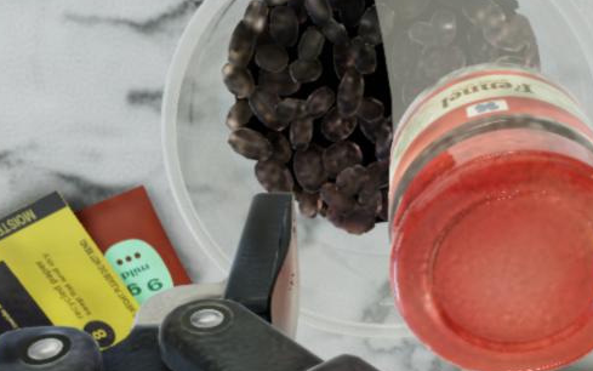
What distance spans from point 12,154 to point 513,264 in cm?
23.4

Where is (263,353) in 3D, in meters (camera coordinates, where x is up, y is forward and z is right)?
(-0.019, 0.108, -0.004)

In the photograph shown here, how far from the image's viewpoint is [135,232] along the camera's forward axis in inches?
13.77

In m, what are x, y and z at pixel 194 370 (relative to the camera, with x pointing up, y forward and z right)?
(-0.021, 0.109, -0.012)

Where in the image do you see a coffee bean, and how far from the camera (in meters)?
(308, 165), 0.244 meters

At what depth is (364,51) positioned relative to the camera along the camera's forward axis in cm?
23.4

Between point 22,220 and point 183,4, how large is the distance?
10.0 centimetres

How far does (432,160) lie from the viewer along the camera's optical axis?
0.165 m

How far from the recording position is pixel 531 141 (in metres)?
0.155

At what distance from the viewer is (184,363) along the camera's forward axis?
0.362ft

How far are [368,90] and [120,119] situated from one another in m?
0.123

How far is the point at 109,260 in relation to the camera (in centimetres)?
35.3

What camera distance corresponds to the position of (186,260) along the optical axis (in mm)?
360

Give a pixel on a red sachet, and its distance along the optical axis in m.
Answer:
(121, 234), 0.350 m

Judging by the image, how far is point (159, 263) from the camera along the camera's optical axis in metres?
0.354
